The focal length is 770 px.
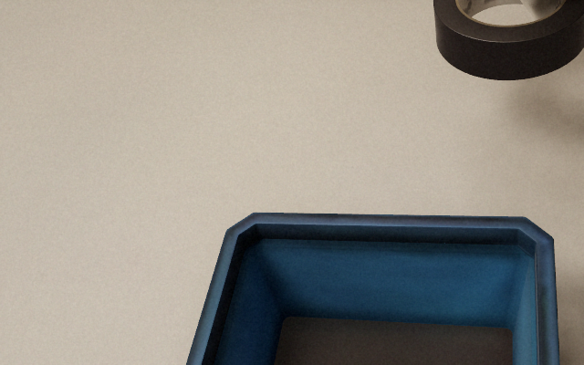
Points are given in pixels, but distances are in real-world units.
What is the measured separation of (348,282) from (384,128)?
0.110 metres

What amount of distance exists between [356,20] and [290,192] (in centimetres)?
13.0

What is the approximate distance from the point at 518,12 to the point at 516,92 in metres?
0.064

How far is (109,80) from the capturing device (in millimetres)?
445

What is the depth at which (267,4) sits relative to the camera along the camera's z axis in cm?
46.5

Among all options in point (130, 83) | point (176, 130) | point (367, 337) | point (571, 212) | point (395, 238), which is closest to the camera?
point (395, 238)

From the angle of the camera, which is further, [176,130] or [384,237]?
[176,130]

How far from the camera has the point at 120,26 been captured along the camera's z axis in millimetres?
480

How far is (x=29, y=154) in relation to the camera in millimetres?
414

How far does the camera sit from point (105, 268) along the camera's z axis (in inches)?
13.79

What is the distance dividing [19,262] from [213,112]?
12.3 centimetres

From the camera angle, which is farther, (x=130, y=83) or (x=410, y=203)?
(x=130, y=83)

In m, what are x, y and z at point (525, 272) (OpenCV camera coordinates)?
(0.080, 0.031, 0.264)

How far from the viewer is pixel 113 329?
327mm

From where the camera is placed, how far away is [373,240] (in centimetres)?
27.3

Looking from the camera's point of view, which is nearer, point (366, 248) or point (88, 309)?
point (366, 248)

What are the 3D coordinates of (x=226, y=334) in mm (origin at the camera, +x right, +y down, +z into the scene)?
(-22, 51, 261)

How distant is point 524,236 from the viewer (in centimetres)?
25.4

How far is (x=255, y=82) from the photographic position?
0.418 meters

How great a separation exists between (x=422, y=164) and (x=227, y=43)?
152 mm

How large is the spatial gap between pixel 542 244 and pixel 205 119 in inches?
8.20

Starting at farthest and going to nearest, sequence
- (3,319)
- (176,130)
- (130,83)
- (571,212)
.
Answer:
(130,83), (176,130), (3,319), (571,212)

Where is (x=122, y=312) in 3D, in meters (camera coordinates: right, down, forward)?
(-0.073, 0.056, 0.332)
